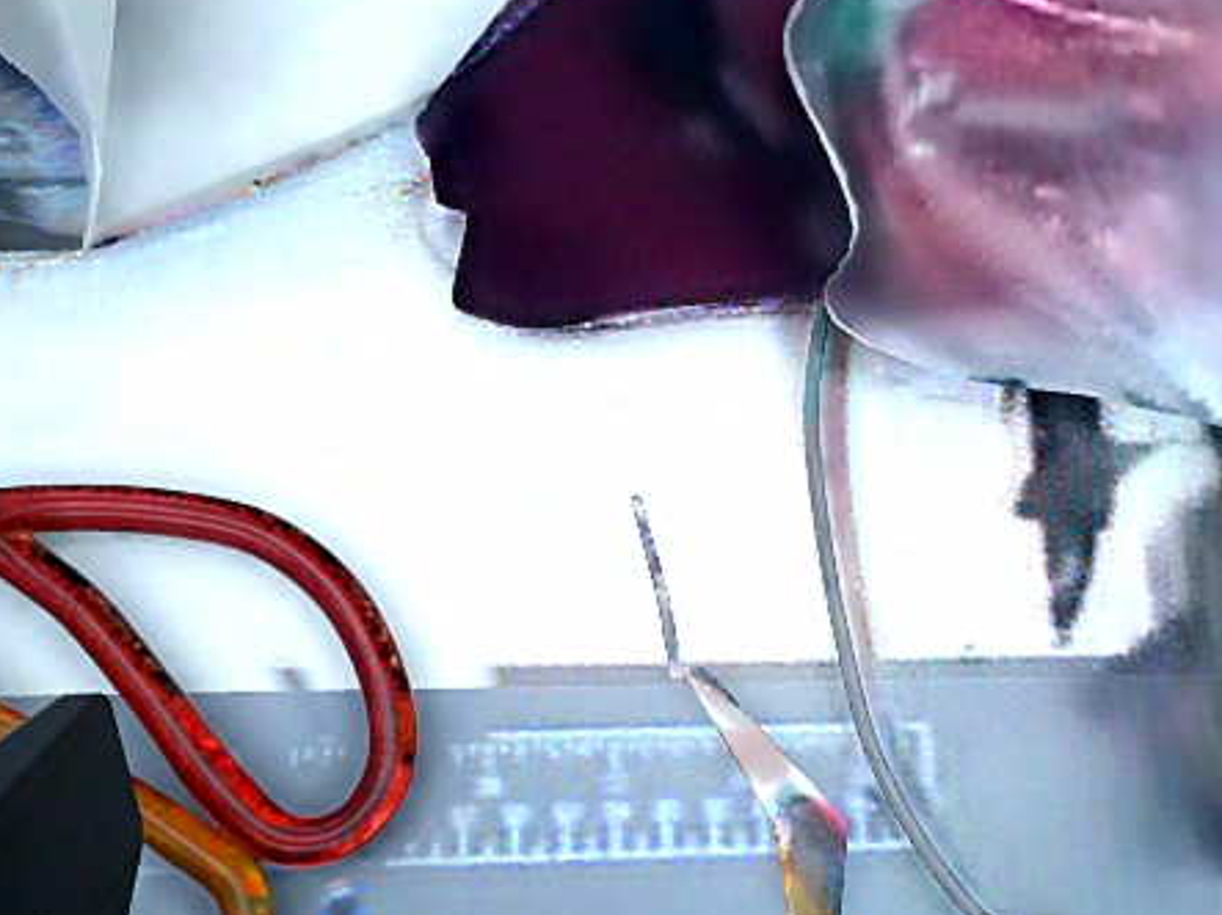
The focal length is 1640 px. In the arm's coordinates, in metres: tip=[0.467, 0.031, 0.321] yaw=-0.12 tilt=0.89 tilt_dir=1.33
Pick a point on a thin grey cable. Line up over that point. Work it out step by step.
Thin grey cable: pixel (848, 657)
Where the gripper would land: (576, 852)
Gap right in the picture ≈ 0.056 m
Gap up in the picture ≈ 0.036 m
Picture right, in the arm's axes = (cos(yaw), sin(yaw)) = (cos(-0.12), sin(-0.12)) = (0.993, -0.120)
Picture up, in the arm's axes = (-sin(yaw), cos(yaw)) = (0.120, 0.993)
Move = gap right × picture right + gap up × picture up = 0.056 × (0.993, -0.120) + 0.036 × (0.120, 0.993) = (0.060, 0.029) m
Goal = tip + move = (0.467, 0.031) + (0.060, 0.029) = (0.527, 0.060) m
Length of the move = √(0.060² + 0.029²) = 0.067 m
Lined up before moving (within 0.02 m)? 0.067 ≥ 0.02, so no
